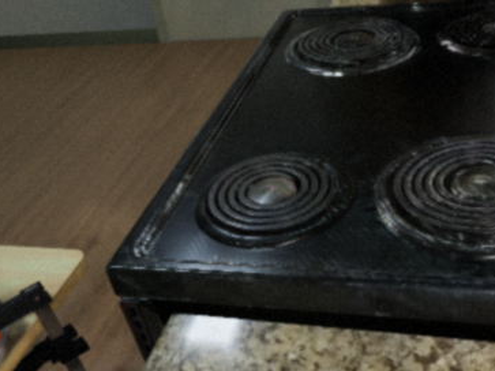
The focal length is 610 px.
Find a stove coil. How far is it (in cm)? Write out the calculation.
Location: (282, 199)
Edge pixels: (208, 193), (335, 193)
Size in the image = 335 − 208 = 127 px
True size ≈ 14.9 cm
Depth = focal length × true size / size in the image = 610 × 14.9 / 127 = 71.6 cm
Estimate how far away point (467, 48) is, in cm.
96.1
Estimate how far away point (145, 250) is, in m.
0.672
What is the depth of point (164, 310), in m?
0.670
